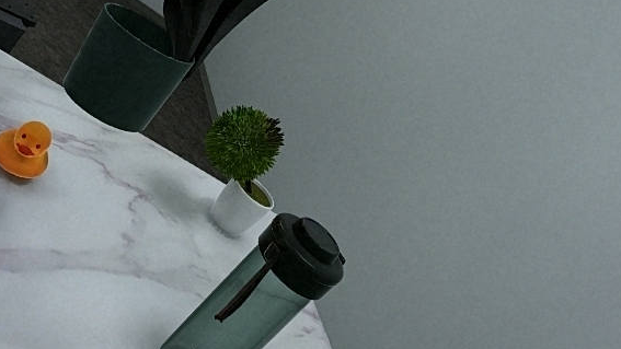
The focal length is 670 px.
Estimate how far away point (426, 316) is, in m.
1.863
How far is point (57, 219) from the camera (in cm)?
74.1
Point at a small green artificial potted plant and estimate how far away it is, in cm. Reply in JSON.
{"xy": [244, 144], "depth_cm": 86.9}
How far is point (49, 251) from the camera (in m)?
0.691
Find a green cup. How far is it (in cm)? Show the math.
Position in the image: (123, 45)
Edges: (83, 42), (167, 98)
Size in the image = sqrt((167 - 83)**2 + (98 - 42)**2) = 101 px
Actual size ~ 8.8 cm
Depth = focal length * actual size / size in the image = 670 * 8.8 / 101 = 58.4 cm
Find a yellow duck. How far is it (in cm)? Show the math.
Position in the image: (23, 154)
Edges: (21, 126), (21, 176)
Size in the image = 176 - 126 = 50 px
Actual size ~ 5.6 cm
Depth = focal length * actual size / size in the image = 670 * 5.6 / 50 = 75.0 cm
